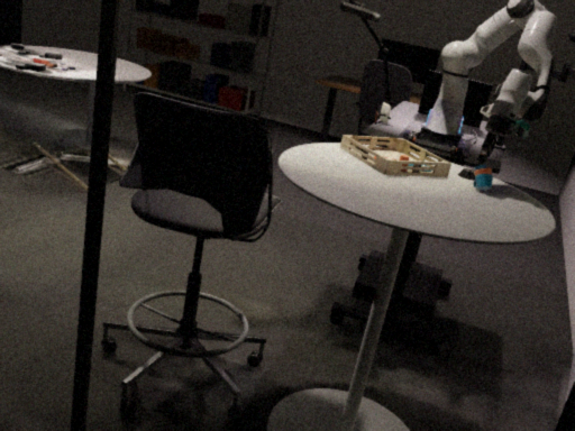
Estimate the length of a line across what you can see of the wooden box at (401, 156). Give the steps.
Physical size ≈ 34.7 cm
Edge pixels: (348, 153), (444, 159)
Size in the image = √((444 - 348)² + (159 - 153)²) = 96 px
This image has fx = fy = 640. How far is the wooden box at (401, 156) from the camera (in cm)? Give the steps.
Depth = focal length · physical size / size in the image = 640 · 34.7 / 96 = 231.3 cm
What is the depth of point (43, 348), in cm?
269.3
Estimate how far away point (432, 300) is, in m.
3.333
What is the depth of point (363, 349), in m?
2.336
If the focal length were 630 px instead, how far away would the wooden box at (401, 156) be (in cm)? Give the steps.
Depth = focal length · physical size / size in the image = 630 · 34.7 / 96 = 227.7 cm
